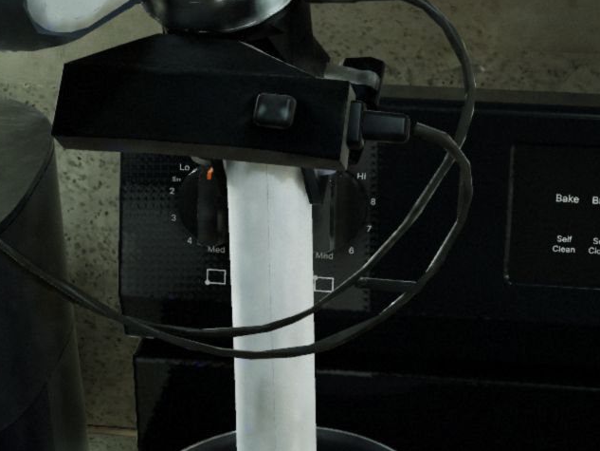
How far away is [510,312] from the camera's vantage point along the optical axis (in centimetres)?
112.8

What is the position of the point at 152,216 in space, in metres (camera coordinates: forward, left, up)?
(1.151, 0.100, 0.006)

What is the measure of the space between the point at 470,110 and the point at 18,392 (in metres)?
0.450

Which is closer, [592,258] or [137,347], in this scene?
[592,258]

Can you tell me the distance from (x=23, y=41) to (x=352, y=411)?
0.579 metres

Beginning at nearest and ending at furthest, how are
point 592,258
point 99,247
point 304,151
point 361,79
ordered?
1. point 304,151
2. point 361,79
3. point 592,258
4. point 99,247

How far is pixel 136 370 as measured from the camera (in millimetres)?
1214

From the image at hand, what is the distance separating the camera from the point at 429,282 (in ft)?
3.717

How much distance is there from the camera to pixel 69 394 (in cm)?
122.2

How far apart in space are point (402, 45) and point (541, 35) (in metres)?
0.097

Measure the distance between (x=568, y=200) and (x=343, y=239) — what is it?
0.485 ft

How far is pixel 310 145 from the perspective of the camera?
738 millimetres

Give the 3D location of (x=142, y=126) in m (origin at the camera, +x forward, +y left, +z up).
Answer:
(0.754, 0.070, 0.044)

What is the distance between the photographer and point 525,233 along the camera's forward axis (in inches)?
44.13

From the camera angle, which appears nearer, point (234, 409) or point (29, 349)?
point (29, 349)

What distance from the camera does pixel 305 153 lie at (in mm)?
738

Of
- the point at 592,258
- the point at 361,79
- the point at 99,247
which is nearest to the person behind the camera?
the point at 361,79

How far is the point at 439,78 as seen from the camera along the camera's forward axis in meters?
1.219

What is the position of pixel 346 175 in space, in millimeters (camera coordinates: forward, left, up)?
(1122, -30, 33)

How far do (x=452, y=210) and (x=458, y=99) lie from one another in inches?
2.86

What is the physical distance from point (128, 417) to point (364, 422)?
25.7 centimetres

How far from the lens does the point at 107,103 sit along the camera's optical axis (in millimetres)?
760

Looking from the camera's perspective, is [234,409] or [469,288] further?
[234,409]
